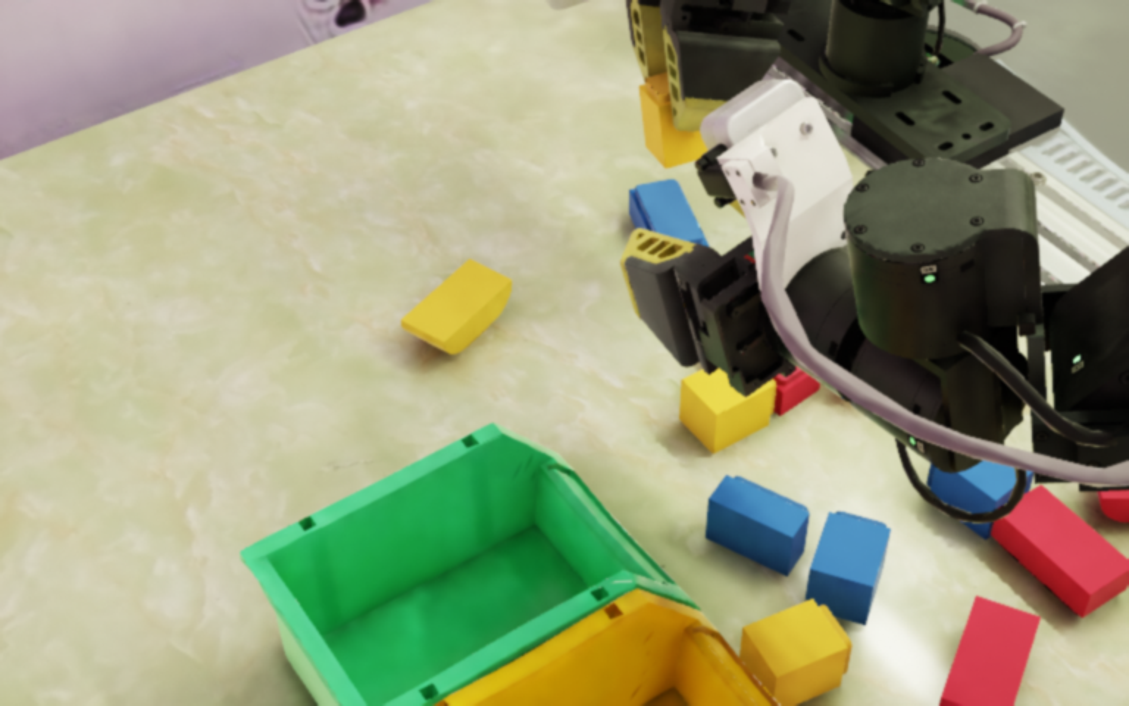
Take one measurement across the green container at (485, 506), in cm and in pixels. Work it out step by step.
True size ≈ 17.0 cm
Opposite edges: (291, 663), (608, 511)
Apparent size = sqrt((608 - 291)^2 + (663 - 511)^2) = 352 px
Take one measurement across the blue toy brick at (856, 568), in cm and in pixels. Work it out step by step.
True size ≈ 3.3 cm
Opposite edges: (814, 556), (880, 576)
Apparent size = sqrt((880 - 814)^2 + (576 - 556)^2) = 69 px
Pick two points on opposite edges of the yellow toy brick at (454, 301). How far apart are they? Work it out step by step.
True size ≈ 3.7 cm
Opposite edges: (438, 285), (483, 330)
Apparent size = sqrt((483 - 438)^2 + (330 - 285)^2) = 64 px
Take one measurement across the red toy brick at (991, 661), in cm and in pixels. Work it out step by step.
True size ≈ 3.1 cm
Opposite edges: (957, 650), (1022, 672)
Apparent size = sqrt((1022 - 957)^2 + (672 - 650)^2) = 69 px
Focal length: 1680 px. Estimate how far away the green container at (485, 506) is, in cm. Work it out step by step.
Depth = focal length * true size / apparent size = 1680 * 17.0 / 352 = 81.1 cm
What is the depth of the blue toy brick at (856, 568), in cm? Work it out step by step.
Depth = focal length * true size / apparent size = 1680 * 3.3 / 69 = 80.3 cm
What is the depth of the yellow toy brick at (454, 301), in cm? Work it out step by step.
Depth = focal length * true size / apparent size = 1680 * 3.7 / 64 = 97.1 cm
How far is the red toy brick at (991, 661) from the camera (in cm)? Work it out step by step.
Depth = focal length * true size / apparent size = 1680 * 3.1 / 69 = 75.5 cm
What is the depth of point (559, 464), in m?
0.85
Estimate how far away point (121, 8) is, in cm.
113.9
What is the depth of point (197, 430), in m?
0.93
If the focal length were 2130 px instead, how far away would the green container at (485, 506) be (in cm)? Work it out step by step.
Depth = focal length * true size / apparent size = 2130 * 17.0 / 352 = 102.9 cm
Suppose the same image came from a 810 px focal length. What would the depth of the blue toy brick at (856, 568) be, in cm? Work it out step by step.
Depth = focal length * true size / apparent size = 810 * 3.3 / 69 = 38.7 cm
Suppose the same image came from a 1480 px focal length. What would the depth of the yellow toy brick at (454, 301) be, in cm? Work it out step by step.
Depth = focal length * true size / apparent size = 1480 * 3.7 / 64 = 85.6 cm
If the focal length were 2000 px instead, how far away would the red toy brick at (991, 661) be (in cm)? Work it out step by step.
Depth = focal length * true size / apparent size = 2000 * 3.1 / 69 = 89.9 cm
